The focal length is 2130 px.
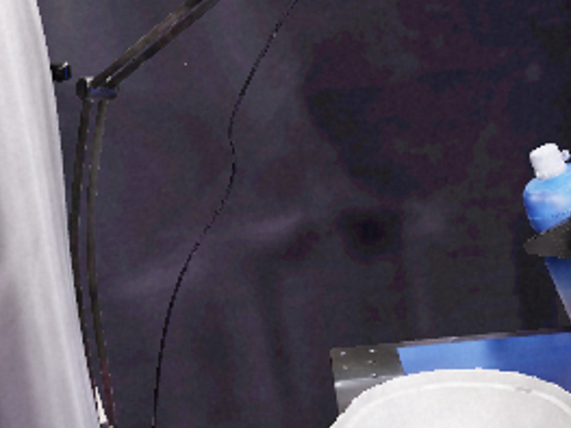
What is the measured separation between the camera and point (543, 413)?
1.941 metres

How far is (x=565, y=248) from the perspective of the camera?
184.5 cm

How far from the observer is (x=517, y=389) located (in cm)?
196.0

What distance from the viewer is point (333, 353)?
215.7 centimetres

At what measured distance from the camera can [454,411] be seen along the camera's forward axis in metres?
1.982

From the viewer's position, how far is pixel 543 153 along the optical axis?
185.5 cm
